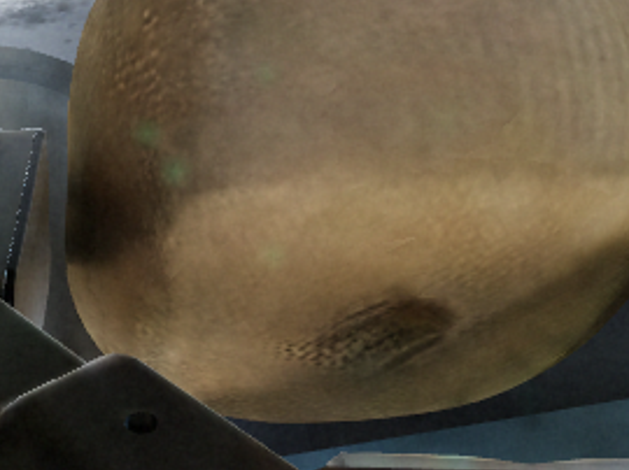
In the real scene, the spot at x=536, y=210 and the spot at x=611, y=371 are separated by 0.10 m, point to point.
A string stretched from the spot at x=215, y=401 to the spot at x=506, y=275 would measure 0.04 m.
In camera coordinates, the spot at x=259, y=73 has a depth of 0.14 m.
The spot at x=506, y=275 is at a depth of 0.15 m.
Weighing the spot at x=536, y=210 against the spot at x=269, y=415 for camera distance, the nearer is the spot at x=536, y=210.
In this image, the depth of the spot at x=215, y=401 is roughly 0.16 m.
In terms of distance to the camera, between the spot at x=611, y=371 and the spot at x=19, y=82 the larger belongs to the spot at x=611, y=371.
